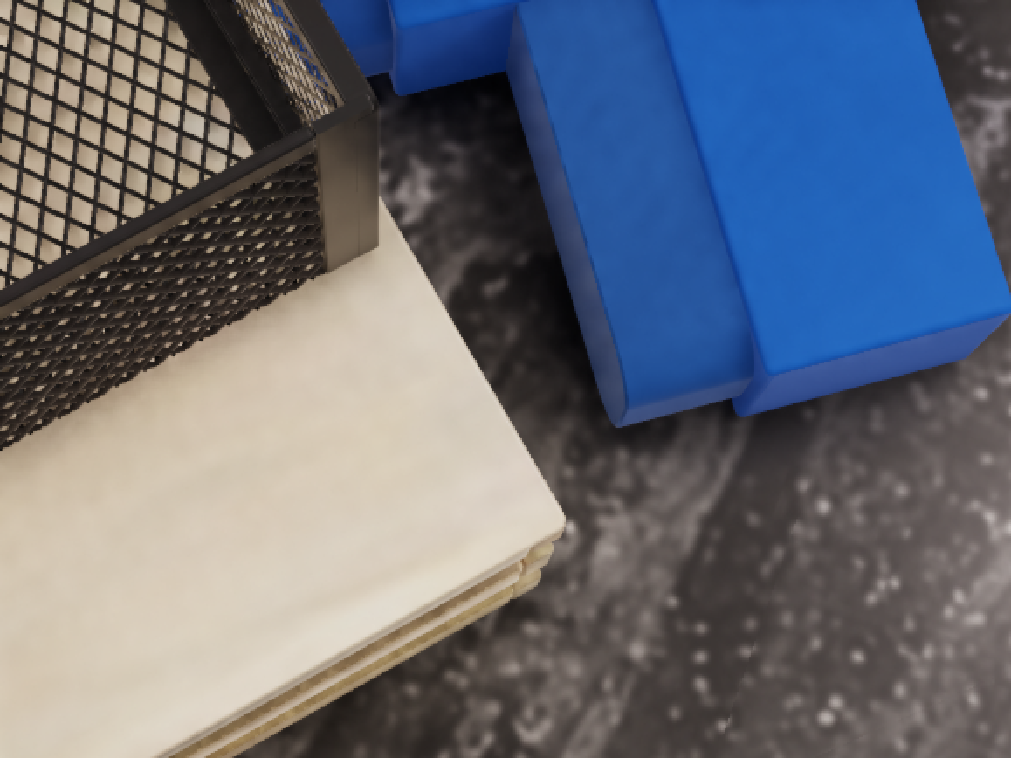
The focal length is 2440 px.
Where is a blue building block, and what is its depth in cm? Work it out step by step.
Location: (718, 199)
Edges: (553, 235), (953, 119)
Size in the image = sqrt((953 - 553)**2 + (235 - 119)**2) = 416 px
Physical size ~ 6.2 cm
Depth = focal length * physical size / size in the image = 2440 * 6.2 / 416 = 36.4 cm
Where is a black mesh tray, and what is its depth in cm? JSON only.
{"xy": [332, 168], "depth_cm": 27.7}
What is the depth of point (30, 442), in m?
0.313
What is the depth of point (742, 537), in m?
0.379
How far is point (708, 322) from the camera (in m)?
0.353
